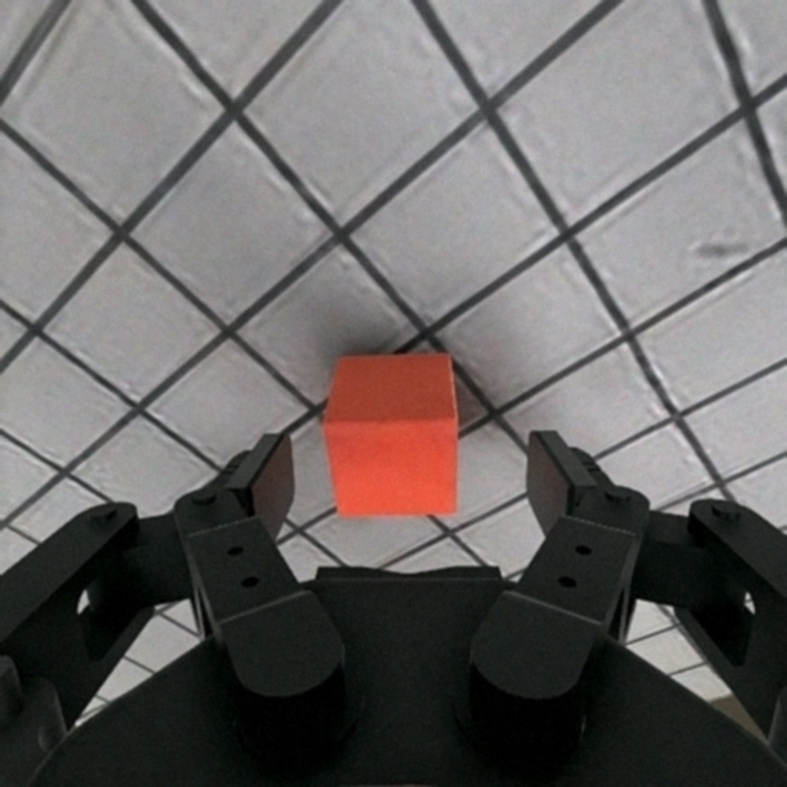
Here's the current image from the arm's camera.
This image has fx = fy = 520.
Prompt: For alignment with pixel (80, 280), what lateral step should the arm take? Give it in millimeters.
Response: left: 96 millimeters

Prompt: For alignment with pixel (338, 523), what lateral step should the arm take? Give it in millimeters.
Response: left: 27 millimeters

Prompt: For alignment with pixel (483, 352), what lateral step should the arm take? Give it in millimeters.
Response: right: 23 millimeters

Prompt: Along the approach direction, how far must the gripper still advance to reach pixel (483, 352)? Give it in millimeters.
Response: 16 millimeters

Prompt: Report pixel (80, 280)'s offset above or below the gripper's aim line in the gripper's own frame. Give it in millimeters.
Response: up: 52 millimeters

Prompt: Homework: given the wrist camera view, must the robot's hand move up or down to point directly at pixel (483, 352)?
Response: up

